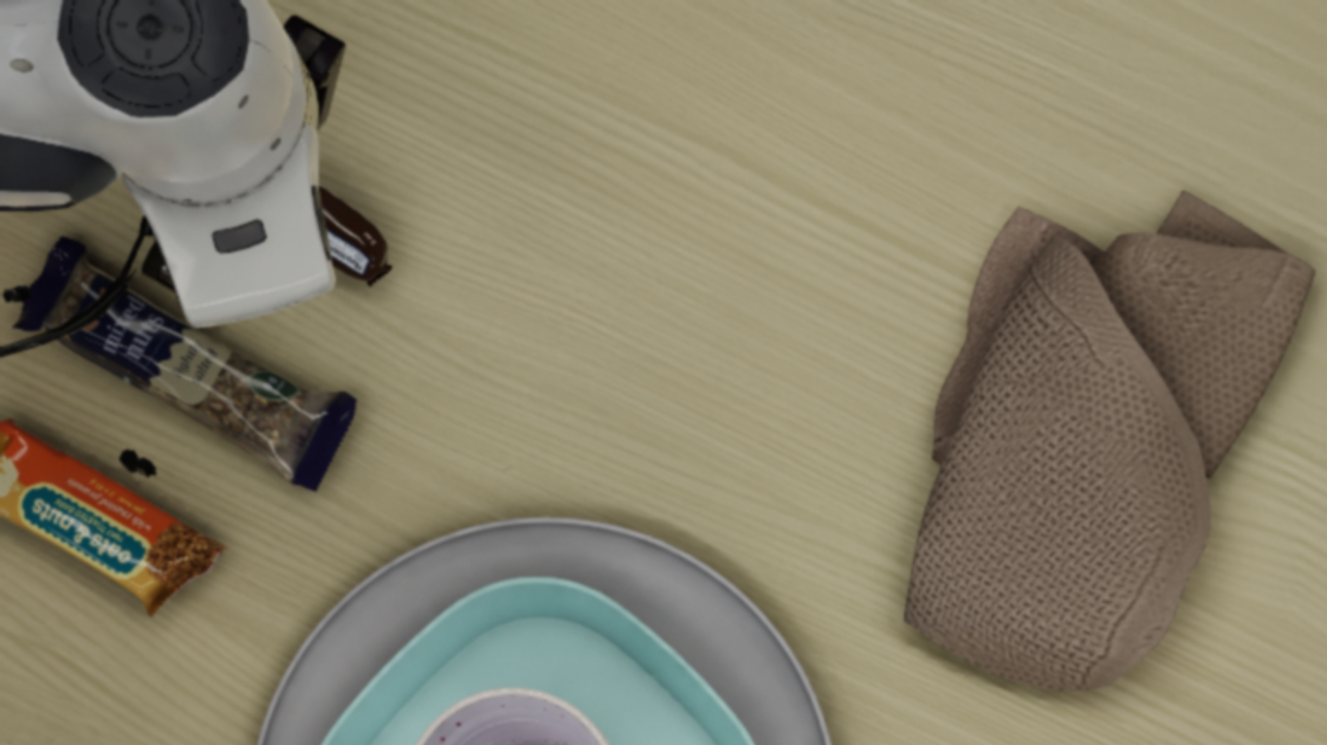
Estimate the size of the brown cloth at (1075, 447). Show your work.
Actual size ≈ 23.8 cm
Edge pixels: (983, 670), (1183, 190)
Size in the image = sqrt((1183 - 983)^2 + (670 - 190)^2) = 520 px
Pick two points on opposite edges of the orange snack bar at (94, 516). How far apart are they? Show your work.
Actual size ≈ 4.0 cm
Edge pixels: (72, 555), (116, 481)
Size in the image = sqrt((116 - 72)^2 + (555 - 481)^2) = 86 px
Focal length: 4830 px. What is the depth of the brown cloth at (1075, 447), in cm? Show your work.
Depth = focal length * actual size / size in the image = 4830 * 23.8 / 520 = 221.1 cm
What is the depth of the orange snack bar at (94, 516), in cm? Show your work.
Depth = focal length * actual size / size in the image = 4830 * 4.0 / 86 = 224.7 cm
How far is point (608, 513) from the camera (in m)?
2.183
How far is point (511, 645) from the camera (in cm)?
217.0
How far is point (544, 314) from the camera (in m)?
2.193
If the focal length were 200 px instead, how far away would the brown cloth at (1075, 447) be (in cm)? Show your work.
Depth = focal length * actual size / size in the image = 200 * 23.8 / 520 = 9.2 cm
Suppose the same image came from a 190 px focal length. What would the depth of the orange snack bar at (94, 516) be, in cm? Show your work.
Depth = focal length * actual size / size in the image = 190 * 4.0 / 86 = 8.8 cm
